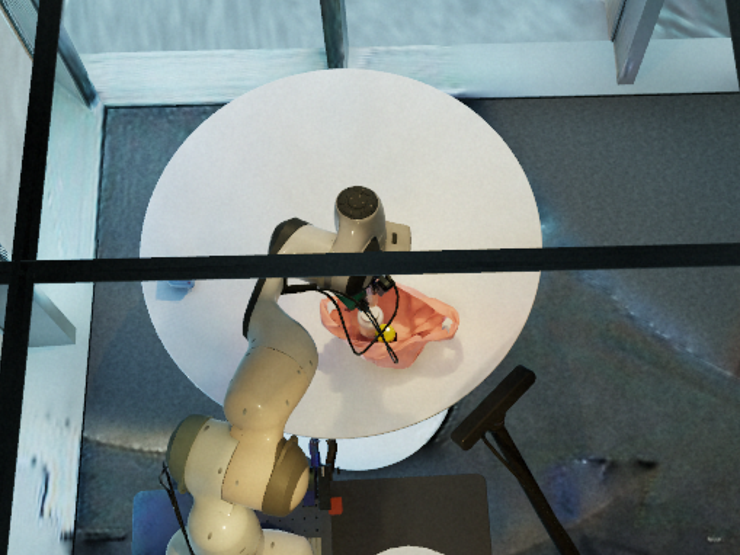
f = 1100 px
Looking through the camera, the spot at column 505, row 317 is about two hundred forty-one centimetres away.
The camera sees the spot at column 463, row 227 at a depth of two hundred fifty centimetres.
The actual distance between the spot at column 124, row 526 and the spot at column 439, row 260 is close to two hundred sixty-eight centimetres.
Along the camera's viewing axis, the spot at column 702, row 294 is three hundred fifty-four centimetres out.
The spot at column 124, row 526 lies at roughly three hundred thirty-three centimetres from the camera.
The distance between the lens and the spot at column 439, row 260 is eighty-nine centimetres.
